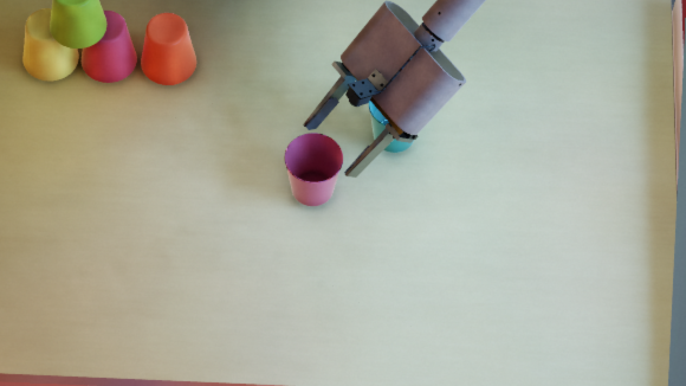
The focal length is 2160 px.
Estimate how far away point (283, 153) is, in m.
2.874
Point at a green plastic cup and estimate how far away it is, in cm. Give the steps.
Position in the image: (69, 21)
Edge pixels: (51, 11), (102, 11)
Size in pixels = 102 - 51 = 51 px
Physical size ≈ 6.8 cm
Depth = focal length × physical size / size in pixels = 2160 × 6.8 / 51 = 288.0 cm
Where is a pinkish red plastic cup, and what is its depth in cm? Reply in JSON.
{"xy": [110, 51], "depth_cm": 287.7}
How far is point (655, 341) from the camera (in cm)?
274.0
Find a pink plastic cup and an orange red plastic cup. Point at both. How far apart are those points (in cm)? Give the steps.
Pink plastic cup: pixel (314, 161), depth ≈ 284.0 cm
Orange red plastic cup: pixel (174, 58), depth ≈ 288.6 cm
Gap in the image plane ≈ 23.2 cm
Depth gap = 288.6 - 284.0 = 4.6 cm
Distance = √(gap in the image plane² + depth gap²) = √(23.2² + 4.6²) = 23.7 cm
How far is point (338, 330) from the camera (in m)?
2.739
